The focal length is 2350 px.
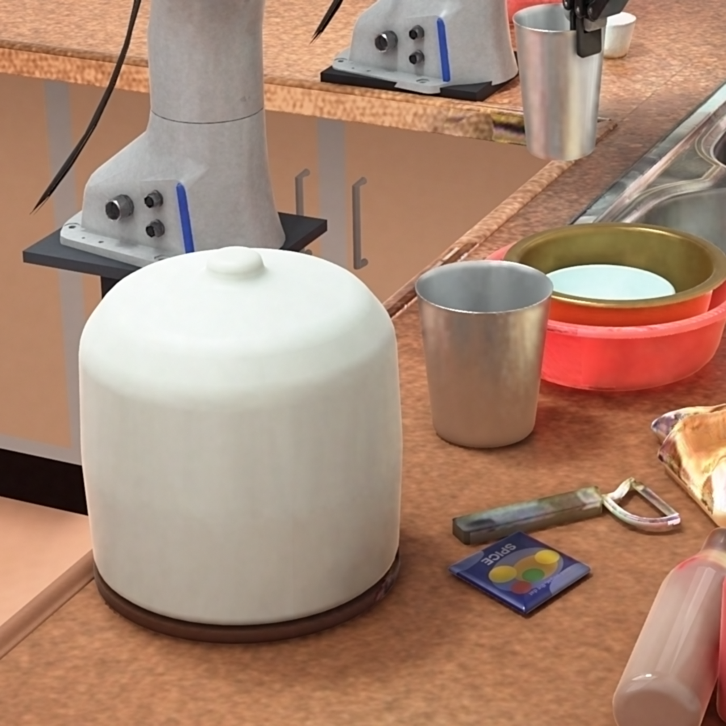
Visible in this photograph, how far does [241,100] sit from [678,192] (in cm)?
53.7

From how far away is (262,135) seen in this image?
7.412ft

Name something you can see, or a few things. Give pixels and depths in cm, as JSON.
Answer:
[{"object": "steel tumbler", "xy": [551, 55], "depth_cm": 194.9}, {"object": "large domed container", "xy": [189, 361], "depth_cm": 157.3}, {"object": "peeler", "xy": [526, 520], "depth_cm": 178.2}, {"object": "blue packet", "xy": [530, 561], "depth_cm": 172.6}, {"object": "steel beaker", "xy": [499, 323], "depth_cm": 185.6}]

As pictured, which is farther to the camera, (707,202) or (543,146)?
(707,202)

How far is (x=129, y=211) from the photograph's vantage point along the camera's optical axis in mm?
2270

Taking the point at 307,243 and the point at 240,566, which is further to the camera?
the point at 307,243

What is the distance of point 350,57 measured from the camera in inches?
111.27

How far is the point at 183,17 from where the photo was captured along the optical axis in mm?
2161

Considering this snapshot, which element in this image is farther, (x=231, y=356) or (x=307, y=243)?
(x=307, y=243)

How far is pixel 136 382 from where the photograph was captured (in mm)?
1585

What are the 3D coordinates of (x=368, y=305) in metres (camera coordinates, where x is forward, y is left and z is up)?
(1.645, -0.004, 0.040)

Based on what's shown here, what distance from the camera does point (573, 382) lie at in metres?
2.002

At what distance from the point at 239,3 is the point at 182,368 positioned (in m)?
0.670

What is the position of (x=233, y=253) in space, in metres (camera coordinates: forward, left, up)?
(1.641, 0.091, 0.076)

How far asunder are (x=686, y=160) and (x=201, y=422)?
3.737 ft

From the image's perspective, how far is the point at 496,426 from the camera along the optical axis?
1904mm

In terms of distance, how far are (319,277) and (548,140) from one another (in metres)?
0.400

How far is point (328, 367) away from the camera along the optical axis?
5.207ft
